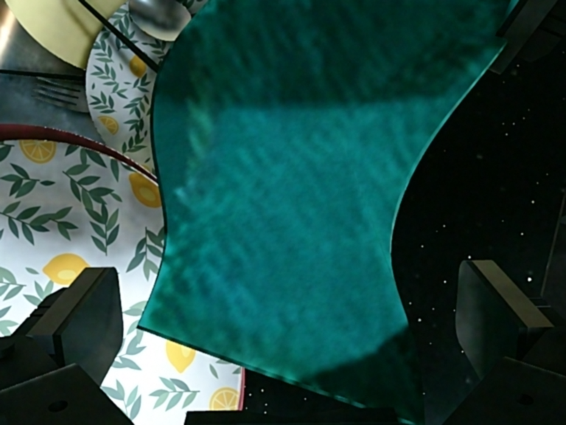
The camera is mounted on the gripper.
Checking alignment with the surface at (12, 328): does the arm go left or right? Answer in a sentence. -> The surface at (12, 328) is positioned to the gripper's left.
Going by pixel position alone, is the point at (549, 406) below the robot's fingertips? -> Yes.
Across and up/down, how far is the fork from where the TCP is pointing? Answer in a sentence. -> For the TCP to aim directly at the fork, the required in-plane correction is 7.4in to the left and 0.2in up.
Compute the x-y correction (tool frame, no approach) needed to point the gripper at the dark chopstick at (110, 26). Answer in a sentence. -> For a straight-on approach to the dark chopstick at (110, 26), shift the end effector 6.1in to the left and 2.9in up.
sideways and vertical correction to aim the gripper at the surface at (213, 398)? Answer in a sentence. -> To point right at the surface at (213, 398), I need to shift 1.3in to the left and 3.4in down.
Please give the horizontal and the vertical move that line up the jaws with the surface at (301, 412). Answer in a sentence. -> The horizontal and vertical correction to target the surface at (301, 412) is 0.3in to the right and 4.1in down.
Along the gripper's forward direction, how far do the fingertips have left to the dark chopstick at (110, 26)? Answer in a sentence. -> Depth-wise, along the approach, the dark chopstick at (110, 26) lies in front of the fingers by 15.4in.
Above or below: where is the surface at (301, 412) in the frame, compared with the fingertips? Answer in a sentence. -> The surface at (301, 412) appears below the fingertips in the frame.
